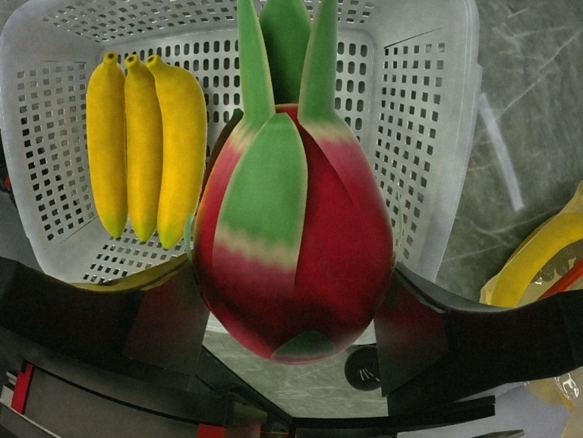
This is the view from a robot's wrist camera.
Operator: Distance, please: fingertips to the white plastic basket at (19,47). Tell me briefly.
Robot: Roughly 27.5 centimeters.
